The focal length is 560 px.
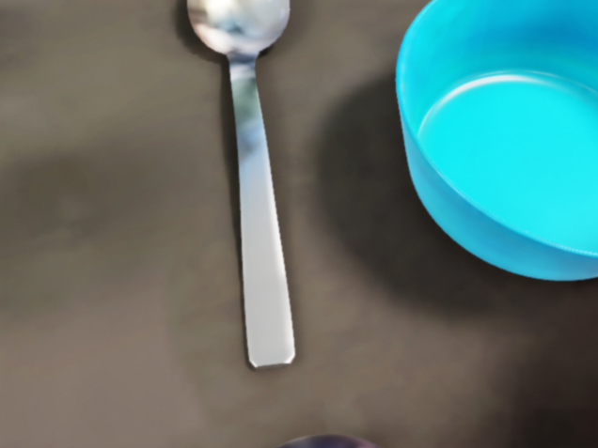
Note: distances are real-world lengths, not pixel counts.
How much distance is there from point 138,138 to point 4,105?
0.059 meters

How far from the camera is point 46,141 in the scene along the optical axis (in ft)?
0.720

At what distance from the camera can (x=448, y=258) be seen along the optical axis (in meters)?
0.196

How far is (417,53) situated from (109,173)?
0.122 metres

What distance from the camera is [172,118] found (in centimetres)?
22.5

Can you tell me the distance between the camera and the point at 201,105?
228 mm

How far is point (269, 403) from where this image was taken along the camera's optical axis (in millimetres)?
173

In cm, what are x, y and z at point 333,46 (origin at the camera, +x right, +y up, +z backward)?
(1.5, 7.7, -24.3)

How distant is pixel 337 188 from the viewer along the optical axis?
0.687 ft

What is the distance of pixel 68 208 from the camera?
205mm

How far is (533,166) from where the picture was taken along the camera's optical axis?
21.1cm

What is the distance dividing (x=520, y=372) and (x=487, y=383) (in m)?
0.012

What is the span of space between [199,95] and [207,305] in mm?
92

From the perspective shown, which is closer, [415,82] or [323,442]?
[323,442]

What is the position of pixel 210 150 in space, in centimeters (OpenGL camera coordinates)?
(-3.5, 2.9, -21.7)

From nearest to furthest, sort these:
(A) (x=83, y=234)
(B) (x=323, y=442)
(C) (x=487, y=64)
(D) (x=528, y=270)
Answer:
(B) (x=323, y=442) → (D) (x=528, y=270) → (A) (x=83, y=234) → (C) (x=487, y=64)
